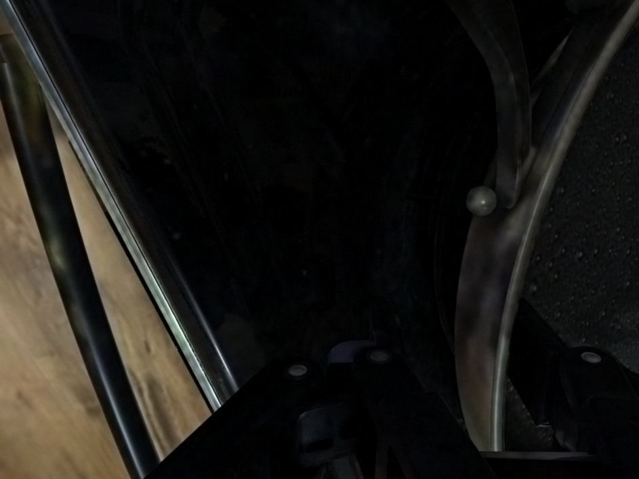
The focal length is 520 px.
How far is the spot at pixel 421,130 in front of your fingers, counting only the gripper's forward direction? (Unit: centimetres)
approximately 2.6 cm
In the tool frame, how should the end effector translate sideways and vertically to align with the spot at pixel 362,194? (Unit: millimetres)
26 mm to the left and 38 mm up
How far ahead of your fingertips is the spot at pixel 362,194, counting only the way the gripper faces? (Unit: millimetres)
approximately 16 mm
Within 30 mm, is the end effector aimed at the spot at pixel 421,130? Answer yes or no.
no
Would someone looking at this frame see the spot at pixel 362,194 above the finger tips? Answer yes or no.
yes
